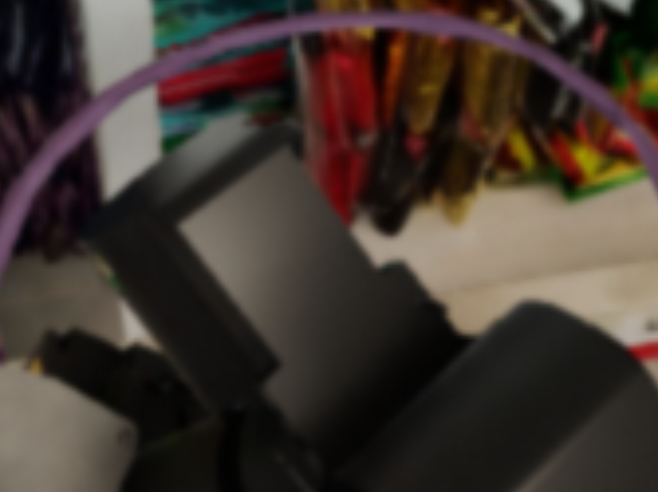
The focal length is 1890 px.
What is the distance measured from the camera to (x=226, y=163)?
467 millimetres

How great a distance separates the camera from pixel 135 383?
1.902ft

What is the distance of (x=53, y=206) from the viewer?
0.942 meters

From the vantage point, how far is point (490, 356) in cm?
44.8

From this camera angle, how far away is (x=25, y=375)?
0.547 m

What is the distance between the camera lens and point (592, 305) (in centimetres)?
92.1

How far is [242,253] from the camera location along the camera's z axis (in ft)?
1.523

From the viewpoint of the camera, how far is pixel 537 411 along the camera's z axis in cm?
43.4

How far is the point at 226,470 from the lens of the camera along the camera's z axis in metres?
0.529
